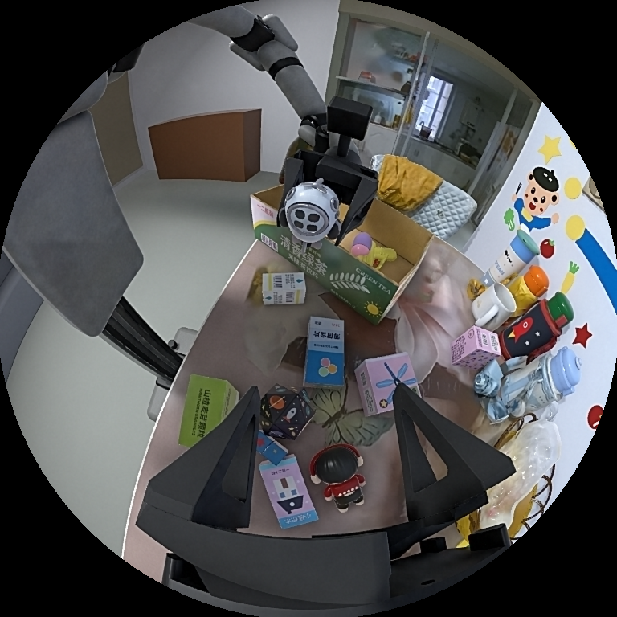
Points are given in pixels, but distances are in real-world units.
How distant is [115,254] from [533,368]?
707mm

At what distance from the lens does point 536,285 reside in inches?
10.74

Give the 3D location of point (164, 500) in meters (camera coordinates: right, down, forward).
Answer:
(-0.041, 0.054, 0.033)

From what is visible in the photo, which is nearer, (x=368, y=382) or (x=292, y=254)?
(x=368, y=382)

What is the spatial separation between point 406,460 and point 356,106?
273 mm

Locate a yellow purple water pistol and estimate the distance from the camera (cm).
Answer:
(363, 243), 39.6 cm

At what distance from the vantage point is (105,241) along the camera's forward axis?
7.46 inches

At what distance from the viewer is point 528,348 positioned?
0.895ft

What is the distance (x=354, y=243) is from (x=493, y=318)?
1.101ft

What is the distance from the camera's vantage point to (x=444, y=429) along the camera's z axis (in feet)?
0.210

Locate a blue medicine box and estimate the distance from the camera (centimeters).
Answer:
[329,335], 29.9 centimeters

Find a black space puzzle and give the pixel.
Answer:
(286,402)

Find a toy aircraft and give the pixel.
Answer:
[310, 204]

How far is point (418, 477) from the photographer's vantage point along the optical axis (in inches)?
2.99

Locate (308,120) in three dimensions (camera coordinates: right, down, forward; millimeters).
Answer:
(1, -310, 259)

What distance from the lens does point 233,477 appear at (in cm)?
7.8

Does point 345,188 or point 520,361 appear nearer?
point 345,188

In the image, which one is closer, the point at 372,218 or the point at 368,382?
the point at 368,382

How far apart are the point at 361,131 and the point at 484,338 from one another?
1.133 feet

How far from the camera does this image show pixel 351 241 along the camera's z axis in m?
0.458

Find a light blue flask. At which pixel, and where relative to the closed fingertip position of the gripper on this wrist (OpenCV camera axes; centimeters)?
(533, 389), offset (36.8, 9.0, 8.9)

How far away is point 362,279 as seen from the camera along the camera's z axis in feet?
0.976
